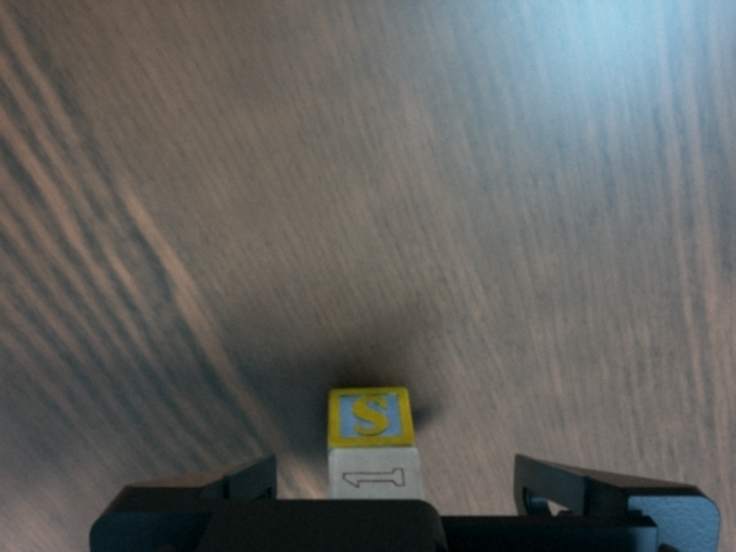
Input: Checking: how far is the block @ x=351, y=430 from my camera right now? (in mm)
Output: 213 mm.
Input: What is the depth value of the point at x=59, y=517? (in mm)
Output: 261 mm.
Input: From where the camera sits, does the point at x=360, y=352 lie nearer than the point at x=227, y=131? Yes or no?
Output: No.
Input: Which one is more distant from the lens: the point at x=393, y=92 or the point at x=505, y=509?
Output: The point at x=505, y=509.
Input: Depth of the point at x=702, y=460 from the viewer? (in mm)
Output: 261 mm.
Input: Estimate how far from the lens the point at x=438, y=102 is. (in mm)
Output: 178 mm.
